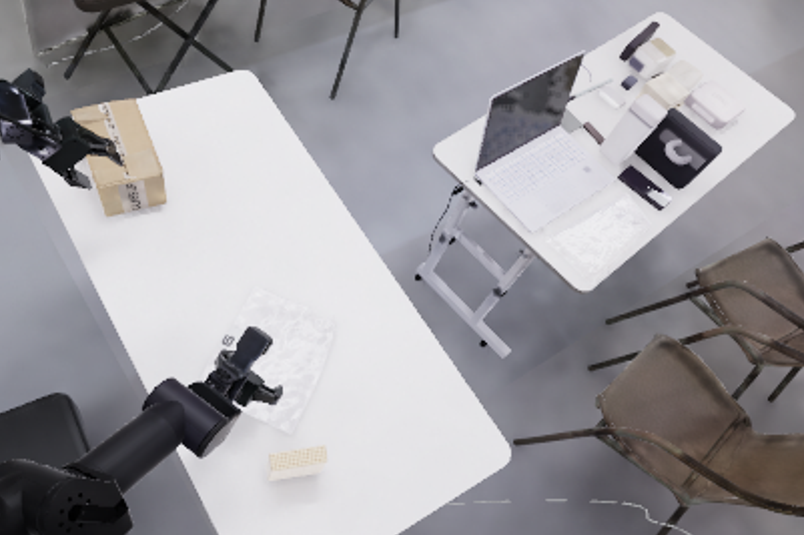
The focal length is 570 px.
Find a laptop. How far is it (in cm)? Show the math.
Location: (550, 169)
Edges: (515, 84), (576, 206)
Size in the image = √((576 − 515)² + (206 − 84)²) = 136 px
True size ≈ 38.2 cm
Depth = focal length × true size ÷ size in the image = 570 × 38.2 ÷ 136 = 160.1 cm
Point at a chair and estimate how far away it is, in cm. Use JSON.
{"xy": [686, 411], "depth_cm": 173.0}
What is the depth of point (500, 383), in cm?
214.3
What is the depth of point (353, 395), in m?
1.188
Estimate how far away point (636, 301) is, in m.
2.383
